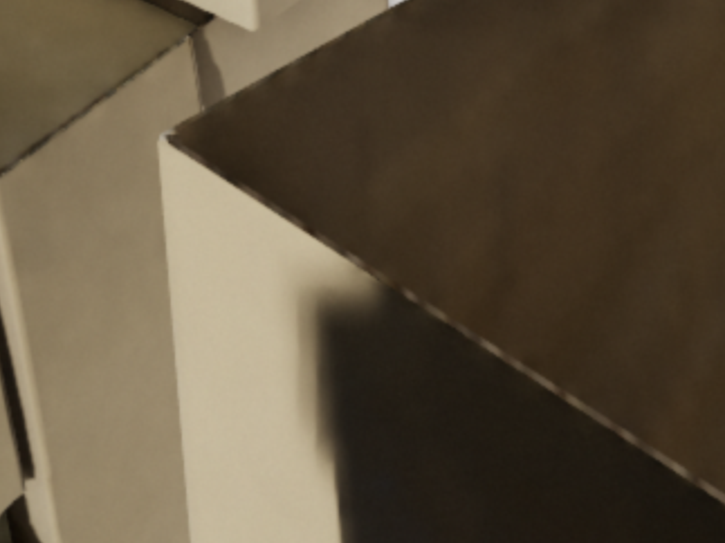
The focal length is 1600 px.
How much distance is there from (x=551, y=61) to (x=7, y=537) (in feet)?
0.940

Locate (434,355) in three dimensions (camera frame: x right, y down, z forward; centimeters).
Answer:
(0.5, 0.6, 10.9)

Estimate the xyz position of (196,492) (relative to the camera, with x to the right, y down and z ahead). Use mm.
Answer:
(-15, 20, 148)

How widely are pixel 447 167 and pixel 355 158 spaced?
1.5cm

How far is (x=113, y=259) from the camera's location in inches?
14.49

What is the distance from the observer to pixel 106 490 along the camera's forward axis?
413mm

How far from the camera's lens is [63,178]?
34.0cm

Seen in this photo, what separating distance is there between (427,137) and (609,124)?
0.108ft

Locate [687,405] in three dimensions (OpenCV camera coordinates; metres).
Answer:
(0.046, 0.019, 0.232)

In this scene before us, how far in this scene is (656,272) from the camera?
0.203 m

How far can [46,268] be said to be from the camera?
13.73 inches

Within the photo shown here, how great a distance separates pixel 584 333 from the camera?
7.72 inches

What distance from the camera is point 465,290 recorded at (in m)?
0.170

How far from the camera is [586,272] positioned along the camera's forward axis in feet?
0.620

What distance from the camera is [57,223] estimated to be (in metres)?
0.345
